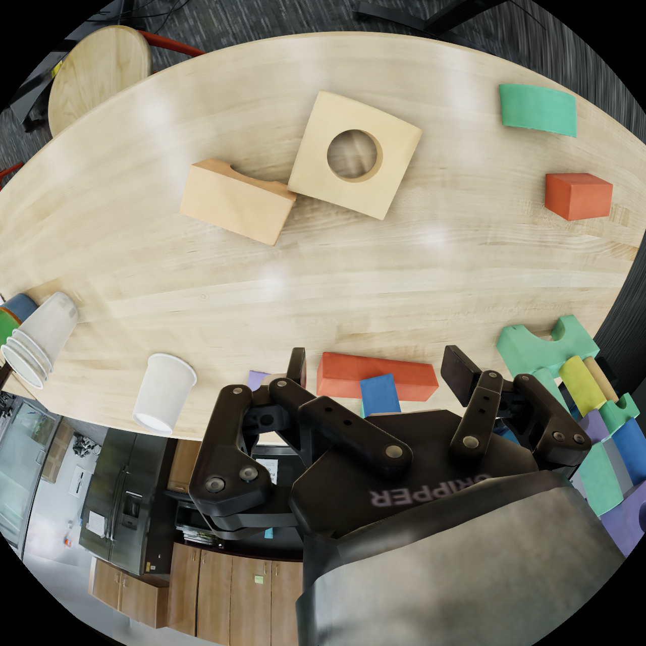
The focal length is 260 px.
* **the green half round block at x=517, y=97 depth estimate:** 10.8 cm.
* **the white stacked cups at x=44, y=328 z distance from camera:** 19.2 cm.
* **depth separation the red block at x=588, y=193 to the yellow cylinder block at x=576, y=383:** 7.3 cm.
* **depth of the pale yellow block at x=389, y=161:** 15.4 cm.
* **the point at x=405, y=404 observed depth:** 40.1 cm.
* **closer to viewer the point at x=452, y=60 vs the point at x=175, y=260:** The point at x=452, y=60.
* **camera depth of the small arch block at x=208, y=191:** 15.0 cm.
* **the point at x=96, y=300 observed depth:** 24.8 cm.
